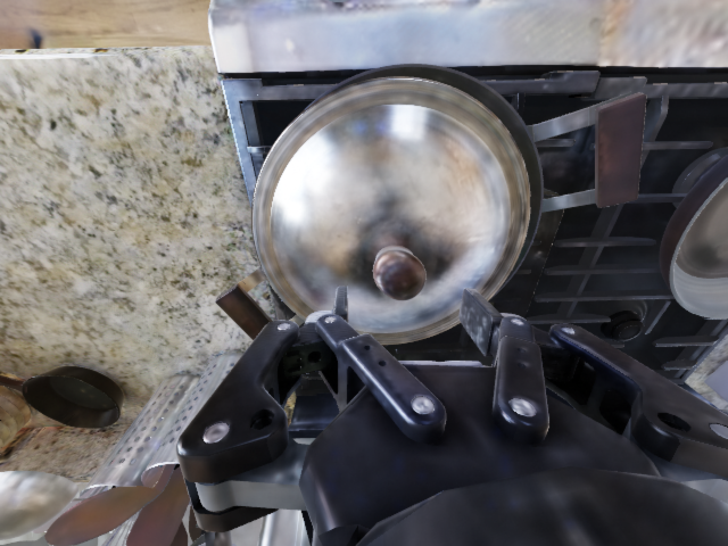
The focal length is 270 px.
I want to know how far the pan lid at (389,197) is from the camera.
around 210 millimetres

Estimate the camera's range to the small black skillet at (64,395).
around 529 millimetres

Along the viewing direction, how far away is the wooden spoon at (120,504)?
around 323 millimetres

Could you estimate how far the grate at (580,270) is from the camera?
around 368 millimetres

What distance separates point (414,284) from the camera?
around 201 millimetres

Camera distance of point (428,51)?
around 258 millimetres

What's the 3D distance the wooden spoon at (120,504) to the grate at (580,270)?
around 658 millimetres

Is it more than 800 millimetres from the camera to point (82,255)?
no

